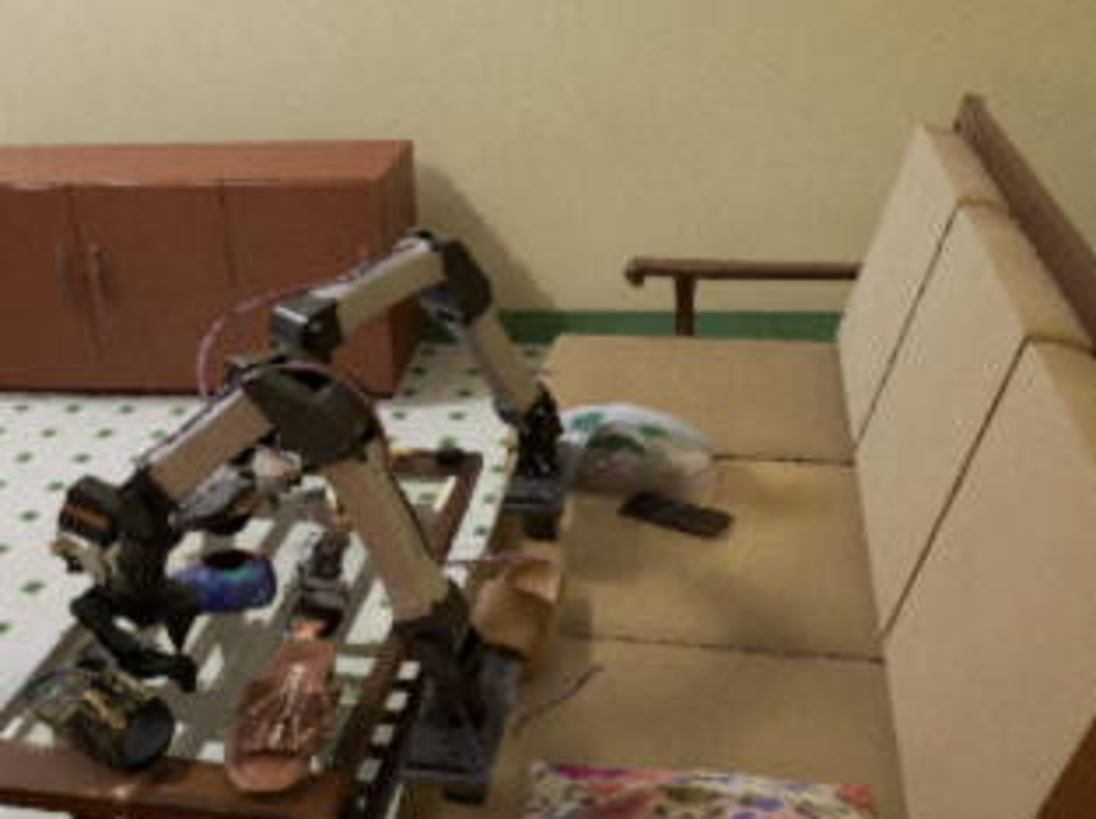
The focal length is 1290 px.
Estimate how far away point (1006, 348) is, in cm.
155.3
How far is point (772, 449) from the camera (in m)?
2.29
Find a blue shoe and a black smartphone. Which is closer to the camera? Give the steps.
Blue shoe: pixel (222, 582), depth ≈ 168.9 cm
Black smartphone: pixel (677, 512), depth ≈ 208.3 cm
Comparison: 168.9 < 208.3
Closer: blue shoe
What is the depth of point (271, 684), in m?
1.54
